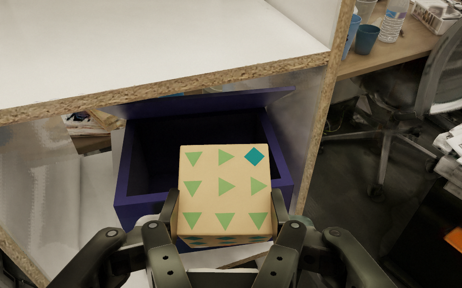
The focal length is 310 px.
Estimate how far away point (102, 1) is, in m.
0.351
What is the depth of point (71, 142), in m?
0.552
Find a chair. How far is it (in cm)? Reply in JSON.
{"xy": [428, 94], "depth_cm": 111.9}
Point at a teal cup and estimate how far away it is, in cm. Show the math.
Pixel: (366, 31)
Opposite edges: (357, 53), (371, 24)
Apparent span = sqrt((371 - 357)^2 + (53 - 24)^2) = 32 px
Actual span ≈ 10.4 cm
Distance from the camera = focal length * actual span / apparent span = 310 * 10.4 / 32 = 100.8 cm
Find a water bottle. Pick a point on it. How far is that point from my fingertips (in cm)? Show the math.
Where the fingertips would meet: pixel (225, 198), depth ≈ 20.5 cm
Water bottle: pixel (390, 27), depth ≈ 110.7 cm
Ahead = object depth - fingertip depth = 110.7 - 20.5 = 90.2 cm
Right of the fingertips ≈ 56.7 cm
Down from the fingertips ≈ -44.7 cm
Distance = sqrt(ahead^2 + right^2 + down^2) = sqrt(90.2^2 + 56.7^2 + (-44.7)^2) = 115.5 cm
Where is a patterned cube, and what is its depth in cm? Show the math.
Pixel: (241, 186)
Opposite edges: (222, 144), (224, 245)
Apparent span = sqrt((224 - 222)^2 + (245 - 144)^2) = 101 px
Actual span ≈ 6.6 cm
Distance from the camera = focal length * actual span / apparent span = 310 * 6.6 / 101 = 20.3 cm
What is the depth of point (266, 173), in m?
0.195
